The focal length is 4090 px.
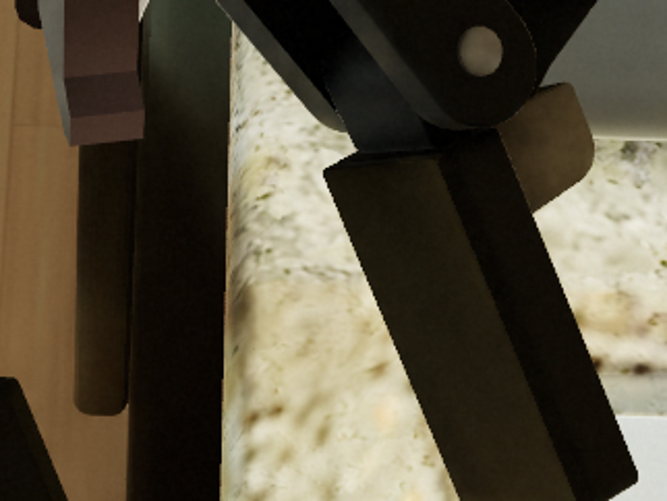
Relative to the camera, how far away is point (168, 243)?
208.2 cm

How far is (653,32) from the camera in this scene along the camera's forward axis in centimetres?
134.2

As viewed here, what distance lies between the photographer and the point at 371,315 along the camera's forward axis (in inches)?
53.68

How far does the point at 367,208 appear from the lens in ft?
1.27

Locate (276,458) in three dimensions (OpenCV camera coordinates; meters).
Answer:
(-0.018, 0.067, 1.319)

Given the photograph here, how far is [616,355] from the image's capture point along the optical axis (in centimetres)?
135.8

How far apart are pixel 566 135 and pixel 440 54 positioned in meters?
0.02

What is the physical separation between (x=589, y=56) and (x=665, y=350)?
10.1cm

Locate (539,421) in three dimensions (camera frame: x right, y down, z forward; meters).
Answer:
(0.019, 0.016, 0.378)

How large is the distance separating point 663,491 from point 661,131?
123 millimetres

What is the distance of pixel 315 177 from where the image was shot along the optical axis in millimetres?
1405

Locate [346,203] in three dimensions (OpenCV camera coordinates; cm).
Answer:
(0.1, -0.4, 38.9)

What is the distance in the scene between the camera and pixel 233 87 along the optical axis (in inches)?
57.07

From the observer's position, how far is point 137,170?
2060 mm

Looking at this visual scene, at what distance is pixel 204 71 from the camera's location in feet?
6.54
